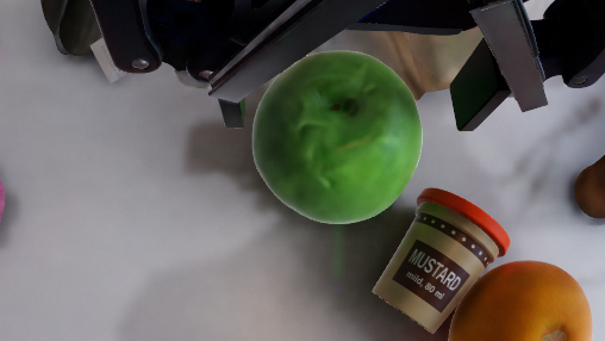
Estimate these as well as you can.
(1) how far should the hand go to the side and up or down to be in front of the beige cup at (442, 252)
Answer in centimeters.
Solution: 4.1 centimeters right / 5.4 centimeters down
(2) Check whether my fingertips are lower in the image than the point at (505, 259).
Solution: no
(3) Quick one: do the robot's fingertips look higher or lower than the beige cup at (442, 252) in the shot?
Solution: higher
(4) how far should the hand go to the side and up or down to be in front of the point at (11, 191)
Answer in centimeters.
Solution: 18.9 centimeters left / 1.2 centimeters down
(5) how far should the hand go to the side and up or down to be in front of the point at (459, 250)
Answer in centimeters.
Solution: 4.8 centimeters right / 5.4 centimeters down
